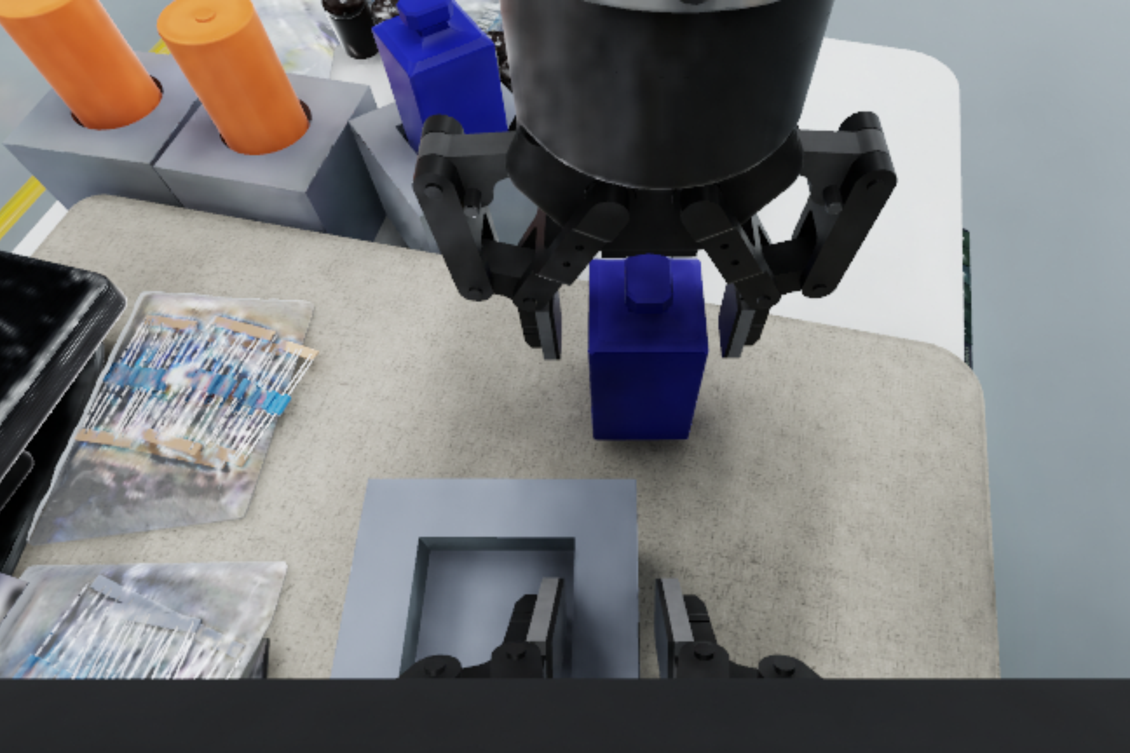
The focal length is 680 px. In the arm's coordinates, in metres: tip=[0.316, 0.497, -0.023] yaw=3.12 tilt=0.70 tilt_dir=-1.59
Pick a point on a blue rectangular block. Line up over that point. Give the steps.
Blue rectangular block: pixel (632, 375)
Spot straight below the gripper: (610, 652)
Gap right in the image ≈ 0.009 m
Gap up in the image ≈ 0.091 m
Image right, in the arm's axes = (cos(yaw), sin(yaw)) = (cos(3.12), sin(3.12)) = (-1.000, 0.022)
Image up, in the arm's axes = (-sin(yaw), cos(yaw)) = (-0.022, -1.000)
Move = gap right × image right + gap up × image up = 0.009 × (-1.000, 0.022) + 0.091 × (-0.022, -1.000) = (-0.011, -0.091) m
Target = tip + move = (0.316, 0.497) + (-0.011, -0.091) = (0.305, 0.406) m
Length of the move = √((-0.011)² + (-0.091)²) = 0.092 m
Lined up before the move (within 0.02 m)? 0.092 ≥ 0.02, so no
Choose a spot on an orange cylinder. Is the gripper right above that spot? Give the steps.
Orange cylinder: pixel (105, 86)
Spot straight below the gripper: (610, 652)
Gap right in the image ≈ -0.271 m
Gap up in the image ≈ 0.277 m
Image right, in the arm's axes = (cos(yaw), sin(yaw)) = (cos(3.12), sin(3.12)) = (-1.000, 0.022)
Image up, in the arm's axes = (-sin(yaw), cos(yaw)) = (-0.022, -1.000)
Move = gap right × image right + gap up × image up = -0.271 × (-1.000, 0.022) + 0.277 × (-0.022, -1.000) = (0.265, -0.283) m
Target = tip + move = (0.316, 0.497) + (0.265, -0.283) = (0.581, 0.214) m
Length of the move = √(0.265² + (-0.283)²) = 0.388 m
Lined up (within 0.02 m)? 0.388 ≥ 0.02, so no
